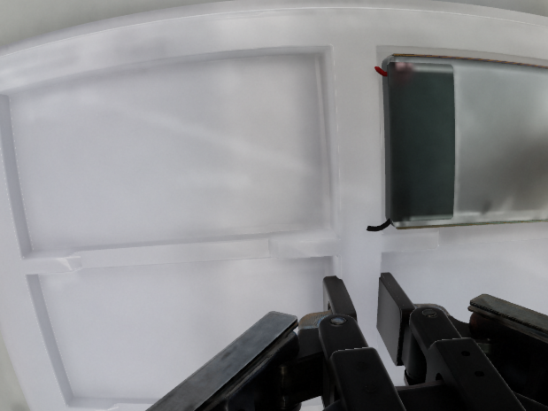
camera depth of the flat battery at (497, 166) (mm):
147
the point at (466, 371)-the point at (435, 134) closer to camera:
point at (466, 371)
the point at (93, 43) vs the point at (537, 290) farther:
point at (537, 290)
true distance the flat battery at (497, 166) to the point at (93, 43) (mm):
157
the point at (261, 365) distance to camera (mm):
102
which farther the point at (91, 374) vs the point at (7, 63):
point at (91, 374)
